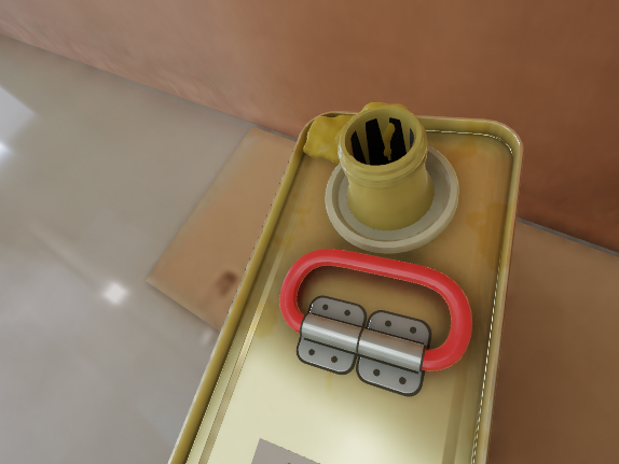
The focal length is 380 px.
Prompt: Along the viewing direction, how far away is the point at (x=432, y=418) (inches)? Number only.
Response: 4.3

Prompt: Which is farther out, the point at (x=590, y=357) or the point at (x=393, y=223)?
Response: point at (x=590, y=357)

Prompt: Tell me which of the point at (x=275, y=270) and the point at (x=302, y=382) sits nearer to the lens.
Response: point at (x=302, y=382)

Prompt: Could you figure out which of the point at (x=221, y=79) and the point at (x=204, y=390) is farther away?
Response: point at (x=221, y=79)

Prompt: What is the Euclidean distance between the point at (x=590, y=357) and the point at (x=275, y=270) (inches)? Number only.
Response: 12.0

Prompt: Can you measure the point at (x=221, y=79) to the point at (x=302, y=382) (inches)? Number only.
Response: 17.4

